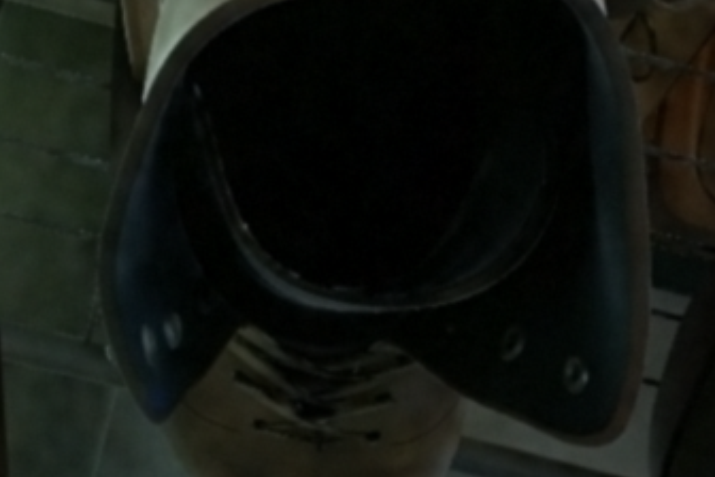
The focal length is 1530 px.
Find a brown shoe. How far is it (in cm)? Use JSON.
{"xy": [407, 228], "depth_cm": 40.1}
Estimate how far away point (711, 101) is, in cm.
59.2
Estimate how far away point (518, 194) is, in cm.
27.1
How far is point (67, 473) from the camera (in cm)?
65.8
